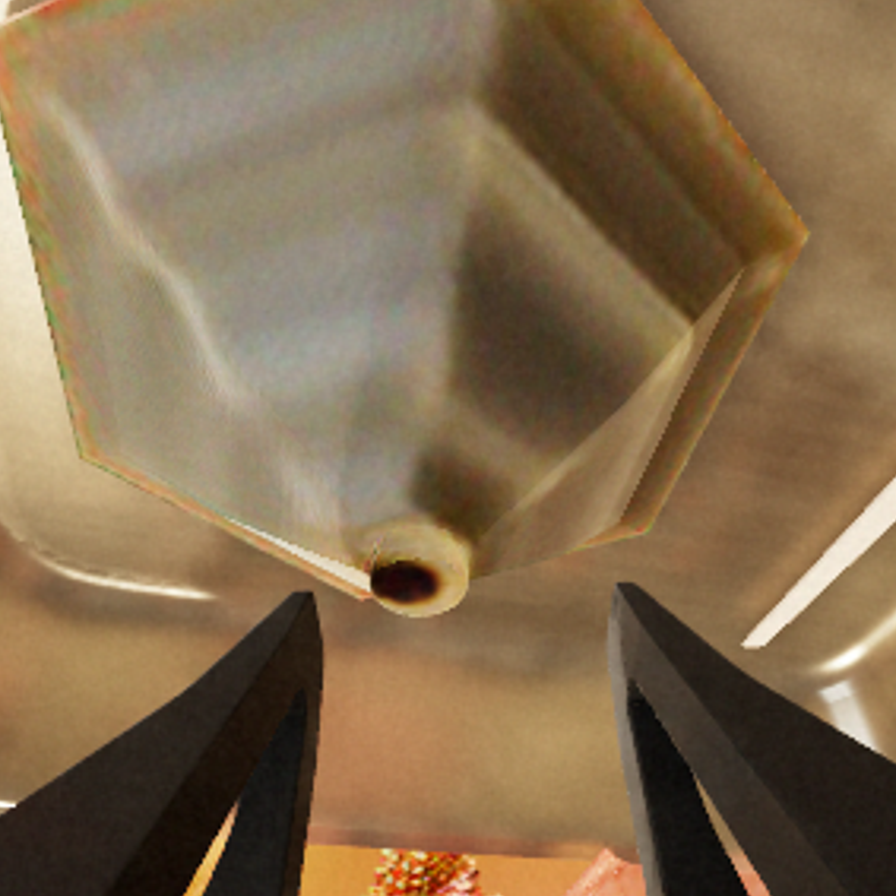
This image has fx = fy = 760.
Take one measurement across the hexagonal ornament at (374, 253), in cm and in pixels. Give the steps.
True size ≈ 13.5 cm
Endpoints: (66, 395), (711, 99)
Apparent size = √((711 − 66)² + (395 − 99)²) = 710 px
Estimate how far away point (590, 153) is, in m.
0.119
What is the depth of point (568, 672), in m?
0.255
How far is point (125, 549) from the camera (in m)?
0.210
